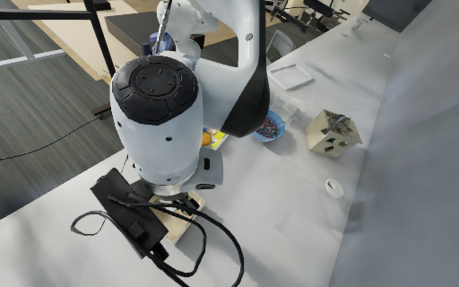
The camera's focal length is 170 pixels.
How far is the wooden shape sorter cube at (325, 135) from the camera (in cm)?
75.3
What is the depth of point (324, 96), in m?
1.101
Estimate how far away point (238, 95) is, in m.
0.213
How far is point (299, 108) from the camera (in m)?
0.964
